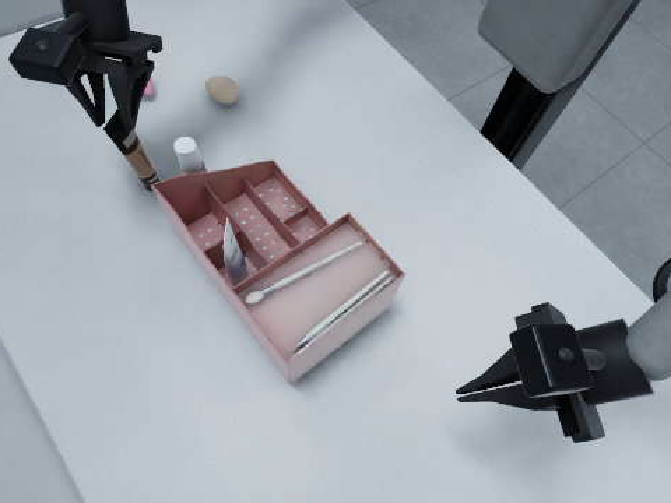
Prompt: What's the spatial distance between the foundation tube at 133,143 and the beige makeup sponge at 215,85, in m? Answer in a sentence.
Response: The direct distance between the foundation tube at 133,143 and the beige makeup sponge at 215,85 works out to 0.186 meters.

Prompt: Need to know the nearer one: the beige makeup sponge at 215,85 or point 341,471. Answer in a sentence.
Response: Comparing the beige makeup sponge at 215,85 with point 341,471, the nearer to the camera is point 341,471.

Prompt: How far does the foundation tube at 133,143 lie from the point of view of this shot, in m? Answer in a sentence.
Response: Measured from the camera, the foundation tube at 133,143 is 0.579 meters away.

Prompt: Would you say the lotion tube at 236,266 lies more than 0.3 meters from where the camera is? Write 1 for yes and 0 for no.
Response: 1

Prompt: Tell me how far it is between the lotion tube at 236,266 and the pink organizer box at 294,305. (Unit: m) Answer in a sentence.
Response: Taking depth into account, the lotion tube at 236,266 and the pink organizer box at 294,305 are 0.080 meters apart.

